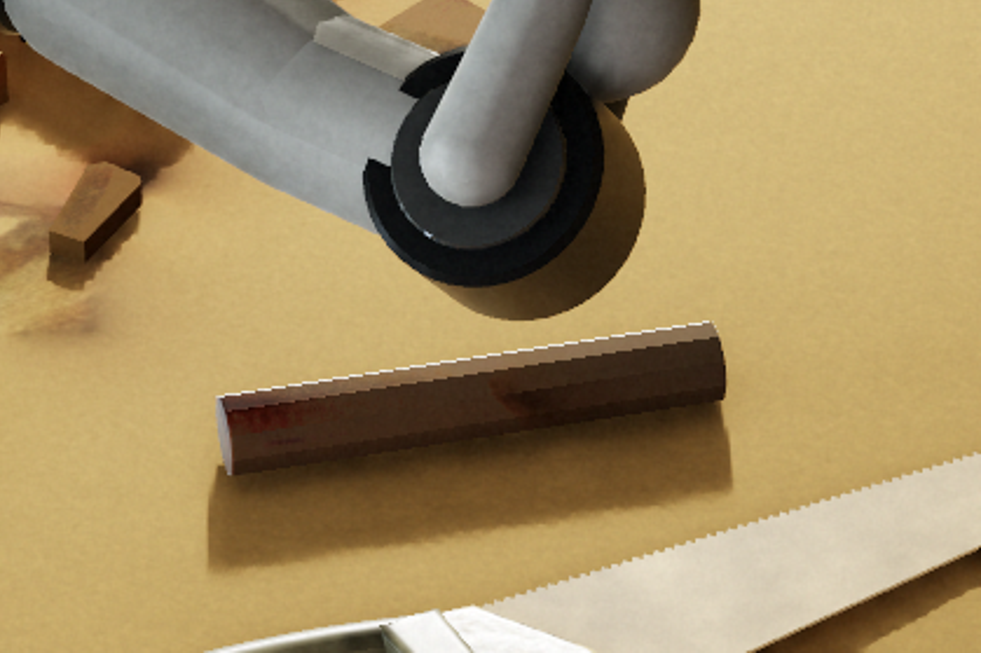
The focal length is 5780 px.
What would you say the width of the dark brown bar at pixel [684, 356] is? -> ~0.03 m
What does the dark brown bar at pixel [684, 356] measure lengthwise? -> ~0.22 m
